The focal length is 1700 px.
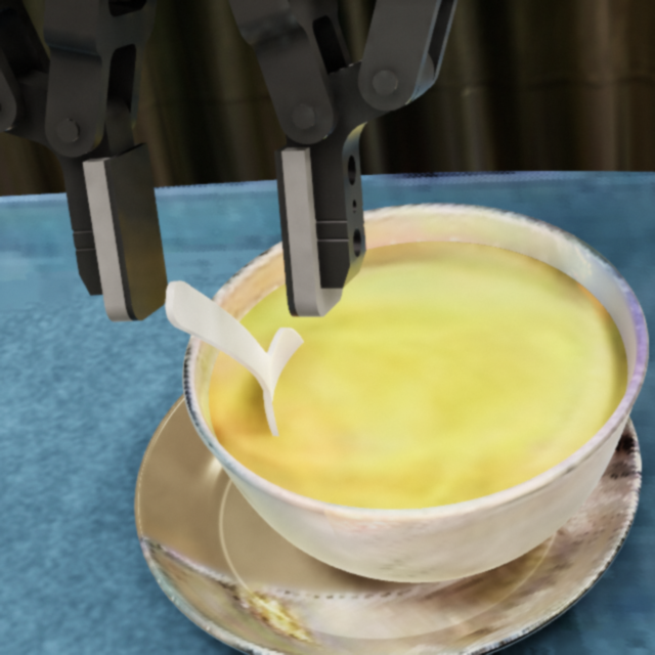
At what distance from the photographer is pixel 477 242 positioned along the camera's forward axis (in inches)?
19.29

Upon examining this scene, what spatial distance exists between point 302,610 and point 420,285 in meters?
0.096

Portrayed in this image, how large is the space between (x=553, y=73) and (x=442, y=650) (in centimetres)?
40.3

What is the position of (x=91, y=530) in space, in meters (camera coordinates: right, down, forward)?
(-0.069, 0.059, 0.497)

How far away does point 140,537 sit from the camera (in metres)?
0.469

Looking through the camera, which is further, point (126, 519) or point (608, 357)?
point (126, 519)

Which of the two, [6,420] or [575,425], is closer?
[575,425]

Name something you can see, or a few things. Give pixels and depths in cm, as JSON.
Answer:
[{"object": "white spoon", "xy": [187, 302], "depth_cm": 36.8}]

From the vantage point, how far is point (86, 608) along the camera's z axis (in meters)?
0.475

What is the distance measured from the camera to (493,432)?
17.03 inches

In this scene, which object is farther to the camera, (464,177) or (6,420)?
(464,177)

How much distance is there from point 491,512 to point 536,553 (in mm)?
67

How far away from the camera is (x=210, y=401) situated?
17.88 inches

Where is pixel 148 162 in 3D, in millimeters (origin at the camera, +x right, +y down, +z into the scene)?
(-41, -38, 391)

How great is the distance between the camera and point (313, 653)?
441 mm

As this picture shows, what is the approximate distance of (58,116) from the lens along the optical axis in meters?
0.370

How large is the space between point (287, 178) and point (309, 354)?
0.110 metres

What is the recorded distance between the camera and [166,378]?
0.543 meters
